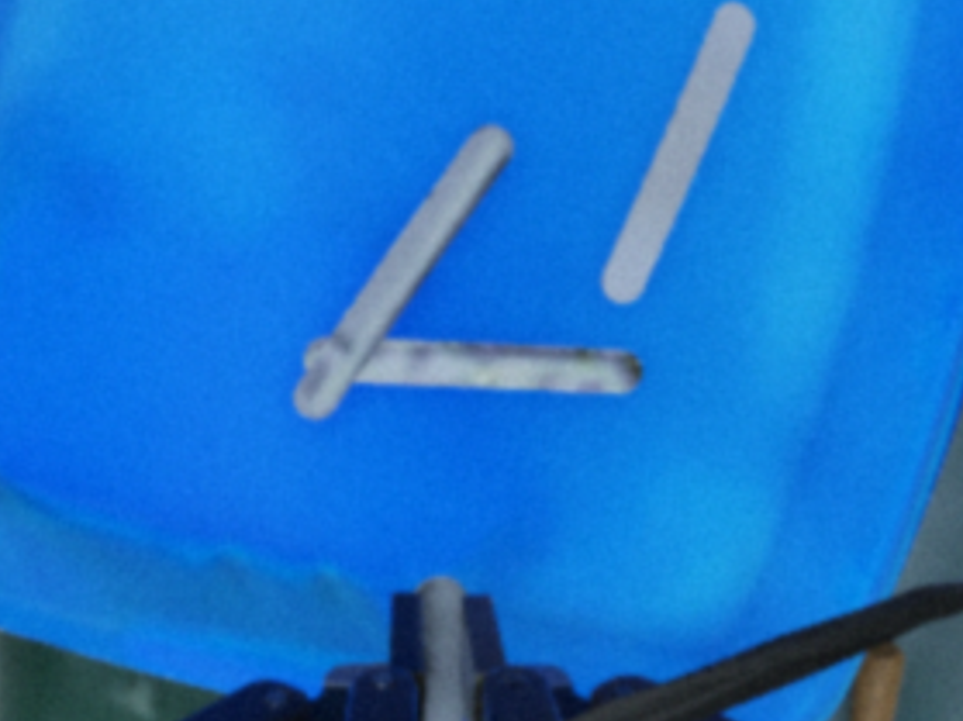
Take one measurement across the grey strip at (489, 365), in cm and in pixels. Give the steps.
Actual size ≈ 8.1 cm
Edge pixels: (370, 360), (641, 372)
Size in the image = √((641 - 370)² + (372 - 360)²) = 271 px
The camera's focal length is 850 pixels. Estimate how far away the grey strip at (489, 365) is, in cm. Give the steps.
Depth = focal length × actual size / size in the image = 850 × 8.1 / 271 = 25.4 cm
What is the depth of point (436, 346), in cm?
24.5
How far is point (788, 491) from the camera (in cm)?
26.0
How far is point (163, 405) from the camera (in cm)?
25.1
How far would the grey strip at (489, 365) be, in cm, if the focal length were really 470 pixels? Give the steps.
Depth = focal length × actual size / size in the image = 470 × 8.1 / 271 = 14.0 cm
